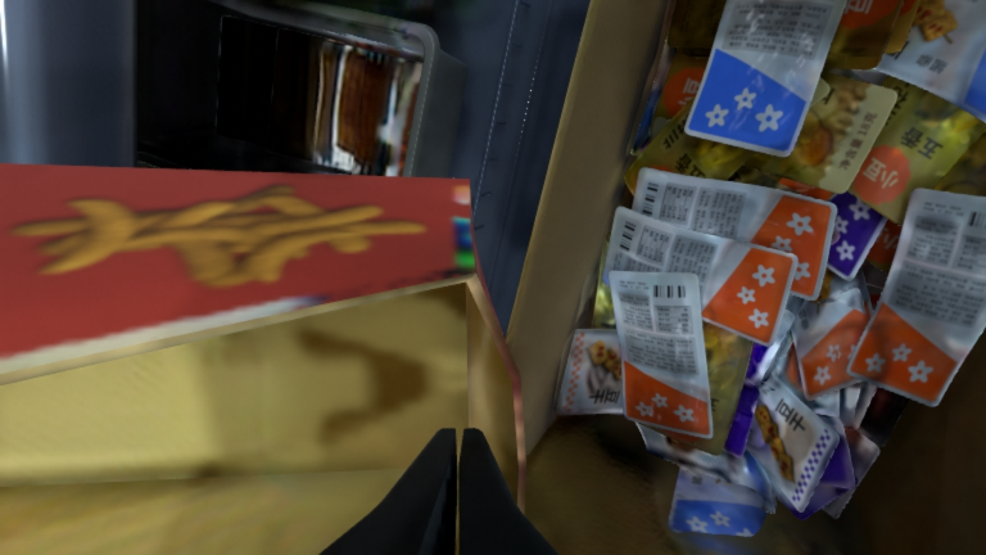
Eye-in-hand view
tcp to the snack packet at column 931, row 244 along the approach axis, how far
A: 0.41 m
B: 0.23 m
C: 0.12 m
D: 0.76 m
B
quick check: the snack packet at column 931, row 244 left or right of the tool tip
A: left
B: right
B
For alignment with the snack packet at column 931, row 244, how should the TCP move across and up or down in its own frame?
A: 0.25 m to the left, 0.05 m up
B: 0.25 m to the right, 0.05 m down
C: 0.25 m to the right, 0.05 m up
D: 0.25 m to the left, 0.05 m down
B
